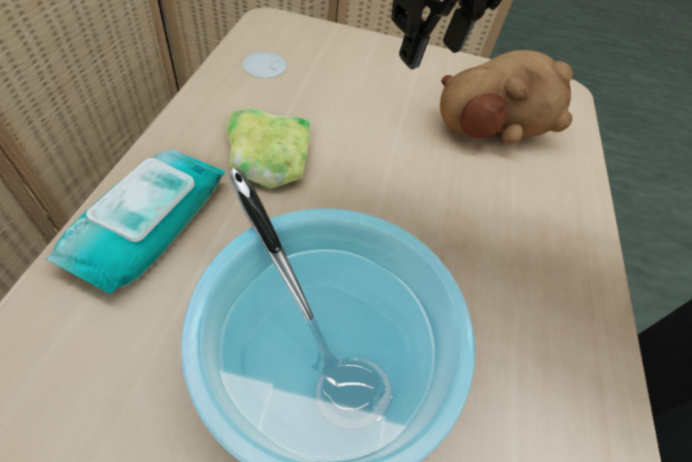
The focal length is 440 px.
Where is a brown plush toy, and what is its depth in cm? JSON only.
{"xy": [539, 92], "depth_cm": 64.0}
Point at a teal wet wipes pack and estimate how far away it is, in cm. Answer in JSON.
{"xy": [121, 226], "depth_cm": 47.4}
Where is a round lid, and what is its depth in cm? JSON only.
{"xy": [267, 65], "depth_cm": 78.1}
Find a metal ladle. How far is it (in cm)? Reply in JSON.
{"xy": [270, 238], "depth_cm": 43.5}
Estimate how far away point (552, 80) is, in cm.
64.5
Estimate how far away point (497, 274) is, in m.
0.56
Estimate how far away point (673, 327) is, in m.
0.66
